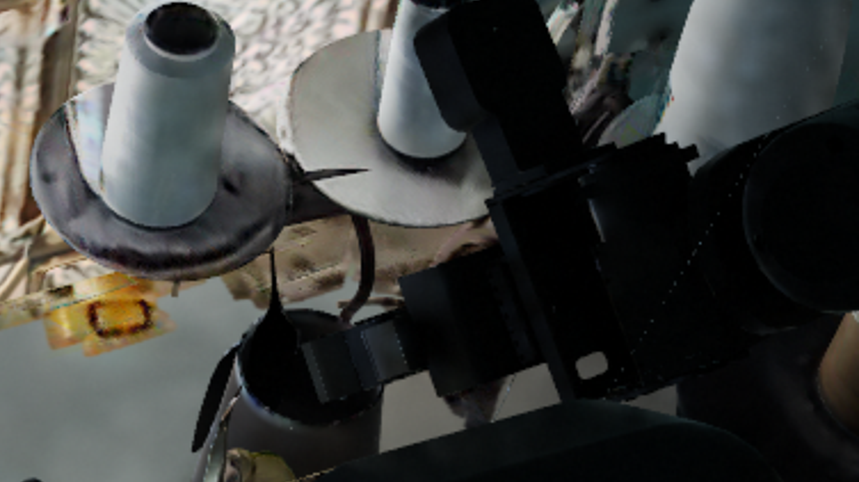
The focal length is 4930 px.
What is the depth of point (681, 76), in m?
2.184
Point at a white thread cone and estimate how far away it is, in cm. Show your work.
Location: (183, 108)
Edges: (110, 109), (225, 125)
Size in the image = √((225 - 110)² + (125 - 109)²) = 116 px
Real size ≈ 5.2 cm
Distance = focal length · real size / size in the image = 4930 · 5.2 / 116 = 221.0 cm
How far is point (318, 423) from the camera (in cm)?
221.3
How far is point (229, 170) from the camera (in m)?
2.280
